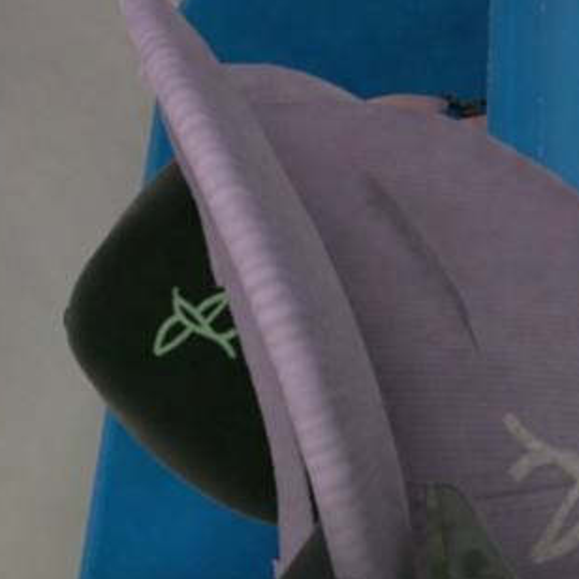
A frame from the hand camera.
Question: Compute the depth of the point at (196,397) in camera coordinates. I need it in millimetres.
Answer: ~501mm.

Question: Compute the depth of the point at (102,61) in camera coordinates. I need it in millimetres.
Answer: ~798mm.

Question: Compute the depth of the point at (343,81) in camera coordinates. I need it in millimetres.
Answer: ~756mm.

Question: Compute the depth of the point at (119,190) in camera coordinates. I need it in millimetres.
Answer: ~820mm.

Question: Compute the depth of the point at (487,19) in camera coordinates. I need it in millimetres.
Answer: ~666mm.

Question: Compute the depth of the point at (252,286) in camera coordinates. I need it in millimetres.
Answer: ~104mm.

